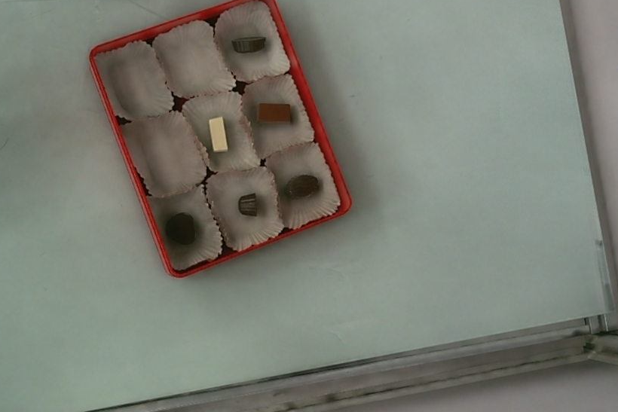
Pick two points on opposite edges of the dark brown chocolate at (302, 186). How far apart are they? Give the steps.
Real size ≈ 3.2 cm
Opposite edges: (285, 186), (316, 186)
Apparent size = 316 - 285 = 31 px
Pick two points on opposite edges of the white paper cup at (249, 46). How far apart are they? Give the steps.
Real size ≈ 8.3 cm
Opposite edges: (234, 6), (262, 80)
Apparent size = √((262 - 234)² + (80 - 6)²) = 79 px
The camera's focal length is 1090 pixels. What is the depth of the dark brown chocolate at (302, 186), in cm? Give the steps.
Depth = focal length × real size / apparent size = 1090 × 3.2 / 31 = 112.5 cm
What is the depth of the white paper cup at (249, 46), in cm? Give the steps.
Depth = focal length × real size / apparent size = 1090 × 8.3 / 79 = 114.5 cm
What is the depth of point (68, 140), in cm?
113.1
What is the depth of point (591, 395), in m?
1.047
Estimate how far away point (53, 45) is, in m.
1.140
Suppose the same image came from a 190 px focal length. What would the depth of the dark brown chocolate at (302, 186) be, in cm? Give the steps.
Depth = focal length × real size / apparent size = 190 × 3.2 / 31 = 19.6 cm
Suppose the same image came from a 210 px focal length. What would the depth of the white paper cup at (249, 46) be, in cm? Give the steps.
Depth = focal length × real size / apparent size = 210 × 8.3 / 79 = 22.1 cm
